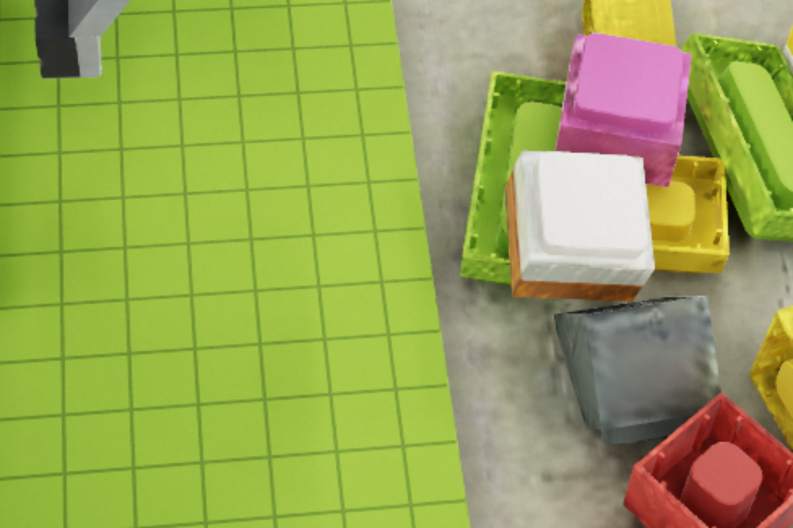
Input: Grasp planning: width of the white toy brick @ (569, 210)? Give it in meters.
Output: 0.037m
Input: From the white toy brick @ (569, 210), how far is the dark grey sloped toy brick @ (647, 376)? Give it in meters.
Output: 0.046m
